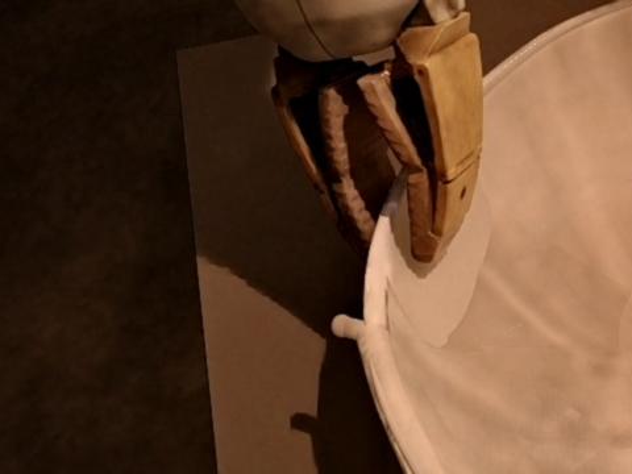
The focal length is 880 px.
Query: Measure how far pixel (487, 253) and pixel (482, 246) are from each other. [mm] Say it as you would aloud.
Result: four millimetres
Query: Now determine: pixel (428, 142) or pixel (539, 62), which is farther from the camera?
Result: pixel (539, 62)
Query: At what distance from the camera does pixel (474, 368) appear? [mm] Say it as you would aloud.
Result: three hundred seventy millimetres
